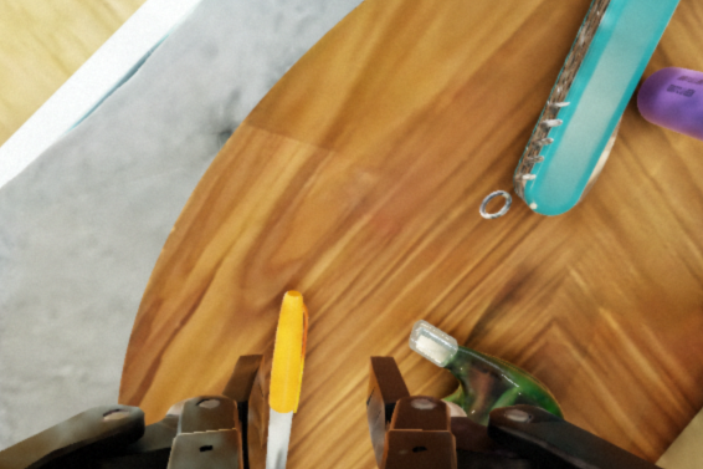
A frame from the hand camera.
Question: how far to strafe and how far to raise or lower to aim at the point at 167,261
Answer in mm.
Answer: Left 56 millimeters, up 29 millimeters.

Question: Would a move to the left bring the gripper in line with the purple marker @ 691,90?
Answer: No.

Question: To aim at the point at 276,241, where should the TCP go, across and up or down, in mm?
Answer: Left 15 millimeters, up 37 millimeters.

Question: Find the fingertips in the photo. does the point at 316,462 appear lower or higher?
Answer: Lower.

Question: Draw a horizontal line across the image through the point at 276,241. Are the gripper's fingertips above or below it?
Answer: Below.

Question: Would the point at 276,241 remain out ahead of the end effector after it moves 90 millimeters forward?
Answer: No.

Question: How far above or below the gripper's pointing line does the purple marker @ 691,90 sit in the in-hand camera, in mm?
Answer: Up 85 millimeters.

